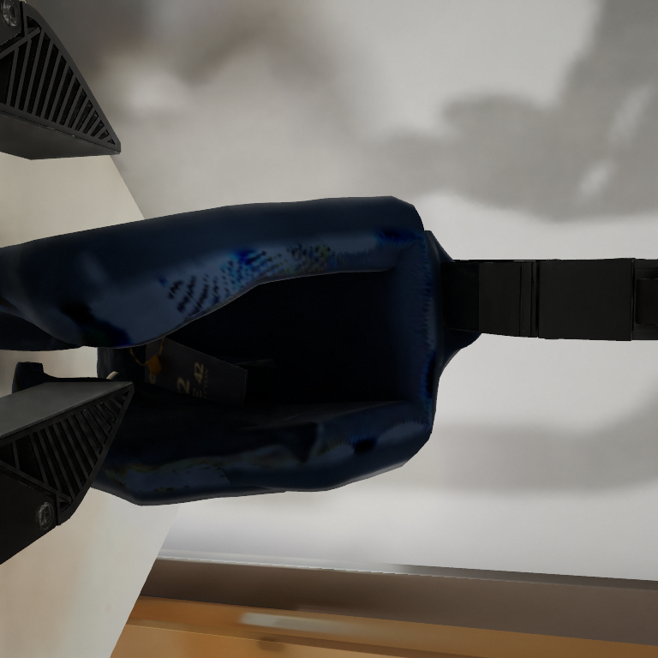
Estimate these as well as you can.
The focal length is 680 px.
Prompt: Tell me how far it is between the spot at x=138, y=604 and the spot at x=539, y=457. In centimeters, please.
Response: 79.8 cm

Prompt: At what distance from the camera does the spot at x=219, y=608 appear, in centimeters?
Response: 109.0 cm

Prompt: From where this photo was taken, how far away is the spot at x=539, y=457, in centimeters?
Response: 67.4 cm

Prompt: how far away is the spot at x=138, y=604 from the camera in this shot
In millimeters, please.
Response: 1162 mm

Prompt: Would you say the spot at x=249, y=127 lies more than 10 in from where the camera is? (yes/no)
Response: yes

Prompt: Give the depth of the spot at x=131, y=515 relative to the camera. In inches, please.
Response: 20.5 in

